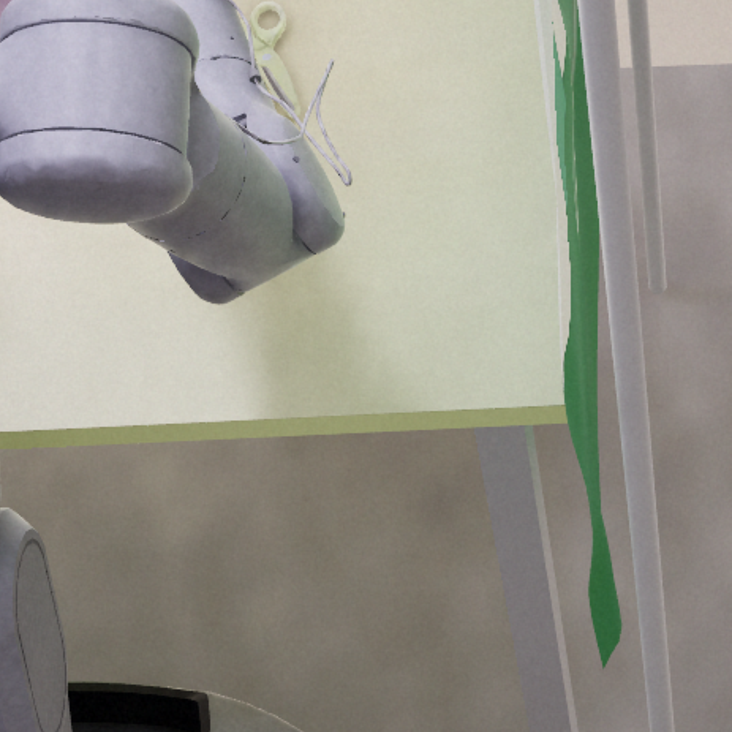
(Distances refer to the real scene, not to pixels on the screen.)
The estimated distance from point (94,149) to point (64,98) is 0.03 m.
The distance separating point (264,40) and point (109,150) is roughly 0.75 m.
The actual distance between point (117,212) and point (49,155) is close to 0.07 m.
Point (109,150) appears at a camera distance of 1.39 m.
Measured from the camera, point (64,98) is 1.40 m away.
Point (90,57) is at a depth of 1.40 m.
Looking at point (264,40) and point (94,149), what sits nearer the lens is point (94,149).
